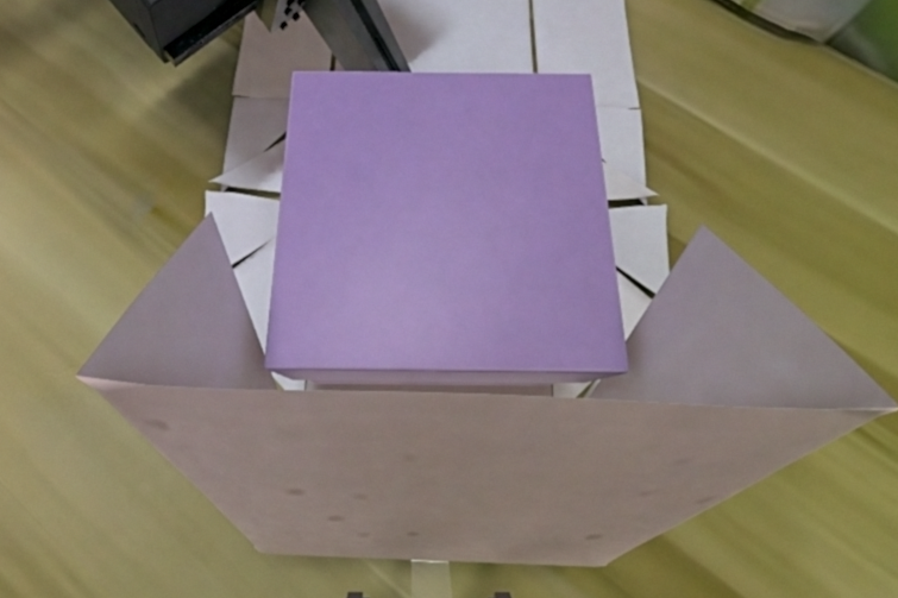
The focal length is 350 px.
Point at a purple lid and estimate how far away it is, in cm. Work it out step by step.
Position in the image: (426, 205)
Endpoints: (277, 225), (611, 228)
Size in pixels = √((611 − 277)² + (228 − 225)²) = 334 px
True size ≈ 11.8 cm
Depth = focal length × true size / size in pixels = 350 × 11.8 / 334 = 12.4 cm
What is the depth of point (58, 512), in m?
0.161
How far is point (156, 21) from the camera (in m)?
0.129
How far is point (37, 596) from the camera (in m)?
0.153
